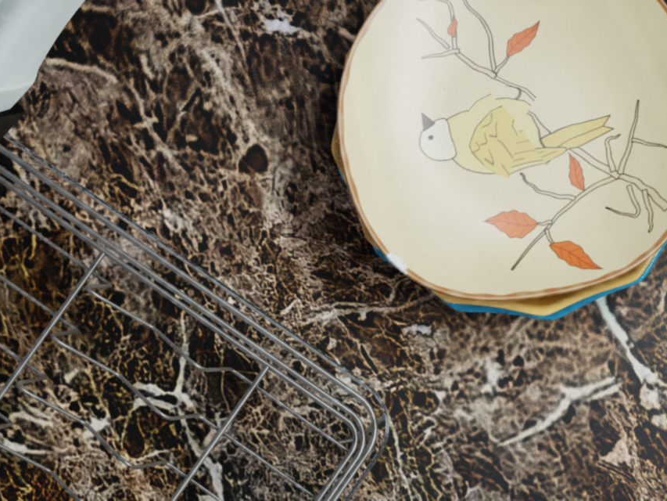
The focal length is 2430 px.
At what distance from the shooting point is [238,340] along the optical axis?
4.346 feet

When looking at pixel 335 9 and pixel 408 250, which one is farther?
pixel 335 9

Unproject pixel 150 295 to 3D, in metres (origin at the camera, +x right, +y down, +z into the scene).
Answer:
(-0.100, 0.025, 1.330)

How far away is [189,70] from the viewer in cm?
135.1

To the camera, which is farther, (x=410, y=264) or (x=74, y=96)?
(x=74, y=96)

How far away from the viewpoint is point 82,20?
4.455ft

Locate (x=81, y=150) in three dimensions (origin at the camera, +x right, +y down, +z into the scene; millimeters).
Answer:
(-140, -55, 1345)

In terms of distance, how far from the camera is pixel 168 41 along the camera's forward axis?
135.4 centimetres

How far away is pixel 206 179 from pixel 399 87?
4.94 inches

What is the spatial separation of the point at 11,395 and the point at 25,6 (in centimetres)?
35.5

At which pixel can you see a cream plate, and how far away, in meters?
[550, 194], 1.283 meters

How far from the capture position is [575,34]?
4.250ft

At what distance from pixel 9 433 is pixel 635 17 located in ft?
1.328

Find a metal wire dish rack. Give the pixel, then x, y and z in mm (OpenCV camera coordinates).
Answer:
(353, 469), at (10, 111, 1229)

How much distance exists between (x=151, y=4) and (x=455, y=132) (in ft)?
0.640

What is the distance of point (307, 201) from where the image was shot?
133.6 cm

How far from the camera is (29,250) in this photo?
4.386ft

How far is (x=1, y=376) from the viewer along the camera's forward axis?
1325mm
